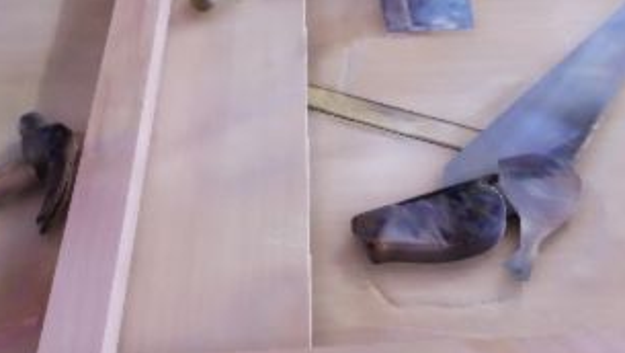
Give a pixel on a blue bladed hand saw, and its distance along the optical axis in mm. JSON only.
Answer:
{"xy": [562, 113], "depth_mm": 1060}

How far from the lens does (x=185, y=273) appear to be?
0.912 metres

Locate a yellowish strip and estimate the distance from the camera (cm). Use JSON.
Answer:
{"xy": [388, 122], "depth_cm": 107.5}

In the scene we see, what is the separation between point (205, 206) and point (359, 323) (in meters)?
0.182

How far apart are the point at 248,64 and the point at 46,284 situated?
312 mm

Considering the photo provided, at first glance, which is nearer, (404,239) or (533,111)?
(404,239)

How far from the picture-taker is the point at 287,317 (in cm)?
87.4

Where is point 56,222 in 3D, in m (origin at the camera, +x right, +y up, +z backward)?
(-0.242, -0.043, -1.007)

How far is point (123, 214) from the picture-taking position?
0.910 metres

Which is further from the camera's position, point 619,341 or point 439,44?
point 439,44

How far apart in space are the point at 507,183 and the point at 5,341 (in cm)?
47.5

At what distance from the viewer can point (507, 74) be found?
3.680 feet

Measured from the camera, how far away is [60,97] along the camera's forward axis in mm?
1133

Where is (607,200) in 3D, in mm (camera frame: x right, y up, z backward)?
(287, -24, -986)

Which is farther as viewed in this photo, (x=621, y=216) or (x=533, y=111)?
(x=533, y=111)

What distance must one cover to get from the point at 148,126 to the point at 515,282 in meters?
0.388

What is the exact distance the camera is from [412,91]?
1.111 metres

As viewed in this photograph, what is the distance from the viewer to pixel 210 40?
1.138m

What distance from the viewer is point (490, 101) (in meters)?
1.093
